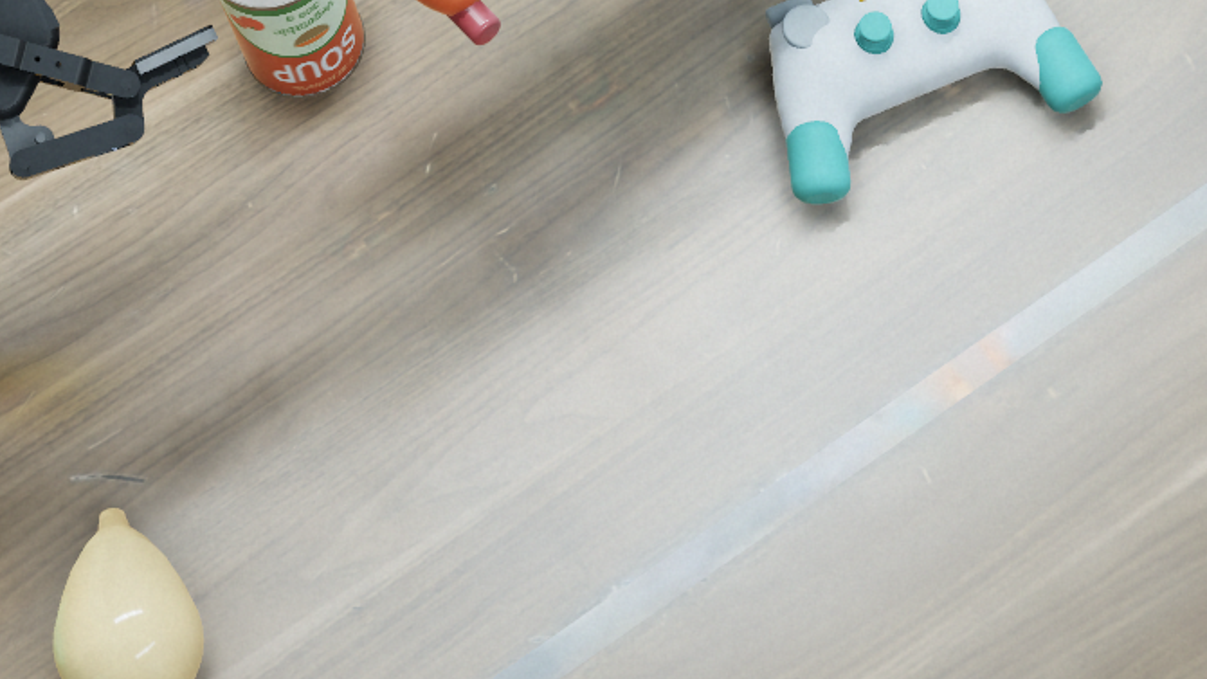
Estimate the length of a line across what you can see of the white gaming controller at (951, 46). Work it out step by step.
Actual size ≈ 14.3 cm
Opposite edges: (778, 113), (1050, 9)
Apparent size = √((1050 − 778)² + (113 − 9)²) = 291 px
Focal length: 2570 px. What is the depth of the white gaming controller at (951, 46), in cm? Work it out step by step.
Depth = focal length × actual size / apparent size = 2570 × 14.3 / 291 = 126.3 cm
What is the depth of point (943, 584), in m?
1.179
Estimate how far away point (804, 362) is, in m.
1.240
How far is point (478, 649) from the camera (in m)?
1.202
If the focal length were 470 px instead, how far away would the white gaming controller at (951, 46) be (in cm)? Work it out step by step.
Depth = focal length × actual size / apparent size = 470 × 14.3 / 291 = 23.1 cm
